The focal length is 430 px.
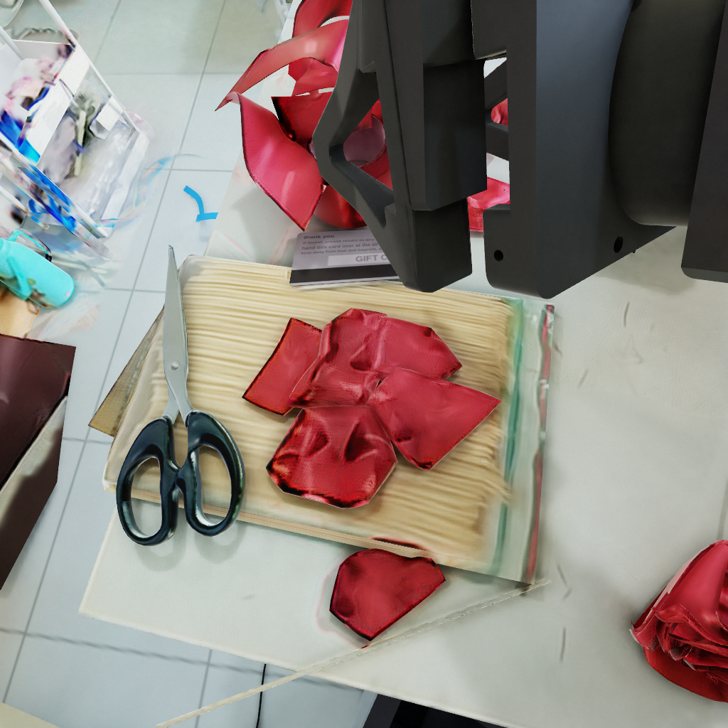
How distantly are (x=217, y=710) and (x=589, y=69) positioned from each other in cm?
108.7

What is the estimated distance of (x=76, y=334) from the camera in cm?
112.4

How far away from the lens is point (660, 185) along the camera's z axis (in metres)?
0.086

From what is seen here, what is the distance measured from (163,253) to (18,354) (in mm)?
424

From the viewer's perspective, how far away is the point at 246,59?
1.406 meters

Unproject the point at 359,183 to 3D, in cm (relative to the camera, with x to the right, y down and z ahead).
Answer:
(-0.1, -5.7, 13.5)

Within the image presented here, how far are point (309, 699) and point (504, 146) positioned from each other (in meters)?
0.984

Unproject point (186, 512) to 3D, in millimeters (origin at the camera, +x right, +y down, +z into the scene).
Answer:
(-93, 78, 226)

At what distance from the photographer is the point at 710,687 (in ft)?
0.671

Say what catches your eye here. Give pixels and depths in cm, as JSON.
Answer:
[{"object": "bamboo skewer", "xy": [252, 691], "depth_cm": 22.0}, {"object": "red petal", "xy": [366, 592], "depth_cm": 22.7}, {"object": "black handled scissors", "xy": [174, 330], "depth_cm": 26.5}]

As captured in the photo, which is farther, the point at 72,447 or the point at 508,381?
the point at 72,447

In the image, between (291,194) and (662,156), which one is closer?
(662,156)

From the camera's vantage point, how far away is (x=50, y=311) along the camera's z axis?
1.154m

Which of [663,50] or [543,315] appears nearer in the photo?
[663,50]

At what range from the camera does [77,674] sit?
86.8cm

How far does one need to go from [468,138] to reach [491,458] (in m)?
0.180

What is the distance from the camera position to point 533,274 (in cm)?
8.7

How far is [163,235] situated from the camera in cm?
120.4
